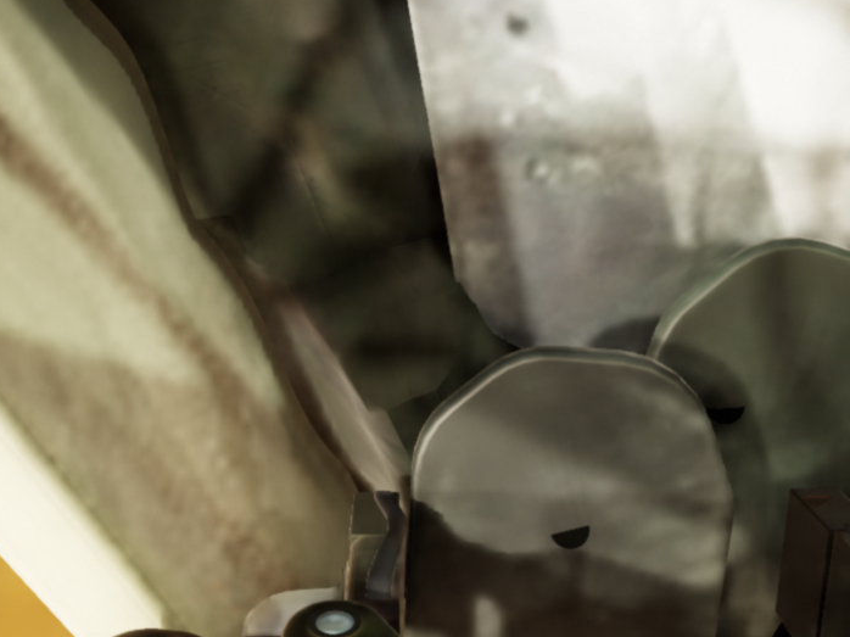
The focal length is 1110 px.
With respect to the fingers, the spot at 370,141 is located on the left.
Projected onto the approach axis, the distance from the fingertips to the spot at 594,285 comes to 2 centimeters.
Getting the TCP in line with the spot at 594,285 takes 0 centimeters to the right and 4 centimeters up.
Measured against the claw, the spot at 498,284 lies left.
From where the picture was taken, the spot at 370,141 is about 17 centimeters away.
